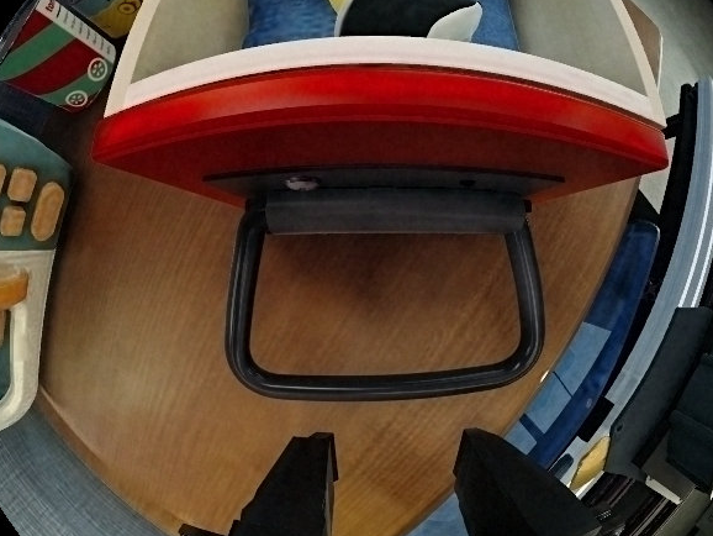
what is the distance from camera to pixel [383, 415] minus the distance to the drawer at [471, 108]
Report lengths in cm.
Answer:
9.2
depth from camera for pixel [99, 64]
Report lengths in cm.
Answer:
11.0
camera distance: pixel [491, 277] less than pixel [537, 353]? Reply YES or NO.
Answer:
NO
Please report the distance between the lens and pixel [426, 469]. Report lengths in cm.
Answer:
12.8
Straight-line distance, pixel [99, 64] to the drawer at [471, 108]? Report lengths in cm.
Answer:
22.4
Range to pixel [288, 241]? Report lengths in cm.
Answer:
12.4
Estimate the distance from the camera to pixel [230, 235]. Report lengths in cm.
Answer:
12.6
